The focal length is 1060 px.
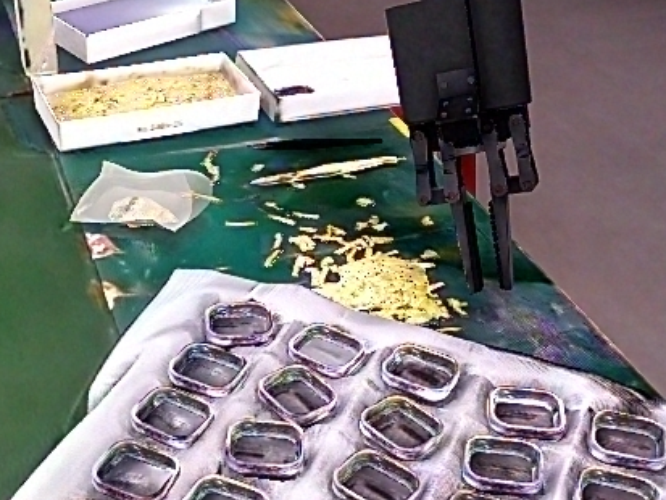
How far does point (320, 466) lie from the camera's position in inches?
25.51

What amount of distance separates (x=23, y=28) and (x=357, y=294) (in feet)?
1.723

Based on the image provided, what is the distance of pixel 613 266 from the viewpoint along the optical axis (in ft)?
7.395

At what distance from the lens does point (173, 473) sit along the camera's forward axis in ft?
2.055

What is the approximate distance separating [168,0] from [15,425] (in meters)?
0.740

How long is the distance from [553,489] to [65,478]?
0.299m

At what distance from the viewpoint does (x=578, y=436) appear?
0.691 meters

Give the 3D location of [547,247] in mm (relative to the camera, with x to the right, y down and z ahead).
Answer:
(454, -4, 2303)

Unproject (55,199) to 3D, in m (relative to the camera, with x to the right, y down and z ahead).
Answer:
(-0.247, -0.046, 0.931)

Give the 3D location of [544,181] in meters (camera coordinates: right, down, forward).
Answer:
(0.493, -0.159, 2.548)

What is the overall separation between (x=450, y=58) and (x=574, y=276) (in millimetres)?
1550

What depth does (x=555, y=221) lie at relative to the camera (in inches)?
94.30

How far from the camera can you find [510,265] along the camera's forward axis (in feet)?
2.494

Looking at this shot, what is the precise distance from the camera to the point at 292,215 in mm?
924

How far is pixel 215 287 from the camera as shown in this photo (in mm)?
800

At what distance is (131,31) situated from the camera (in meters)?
1.196

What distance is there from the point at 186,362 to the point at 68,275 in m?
0.160

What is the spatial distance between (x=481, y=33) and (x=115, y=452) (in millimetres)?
366
